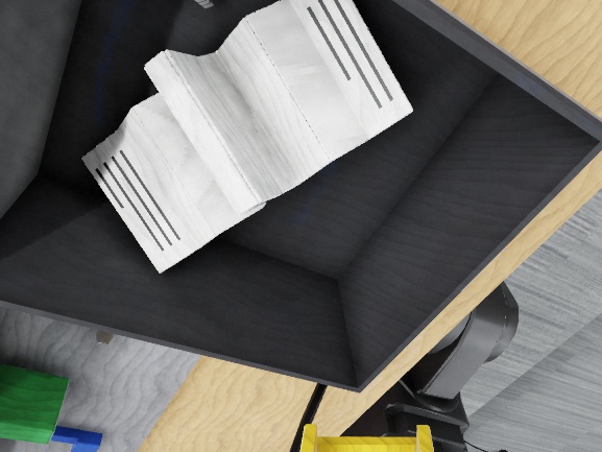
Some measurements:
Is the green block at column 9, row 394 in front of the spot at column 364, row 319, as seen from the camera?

No.

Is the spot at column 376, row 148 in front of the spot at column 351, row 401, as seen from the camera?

Yes.

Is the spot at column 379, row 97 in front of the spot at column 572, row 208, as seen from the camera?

Yes.

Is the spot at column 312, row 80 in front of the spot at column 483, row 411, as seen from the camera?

Yes.

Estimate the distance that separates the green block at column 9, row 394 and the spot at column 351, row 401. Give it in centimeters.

18.5 centimeters.

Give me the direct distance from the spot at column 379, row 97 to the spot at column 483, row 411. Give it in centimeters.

191.0 centimeters.

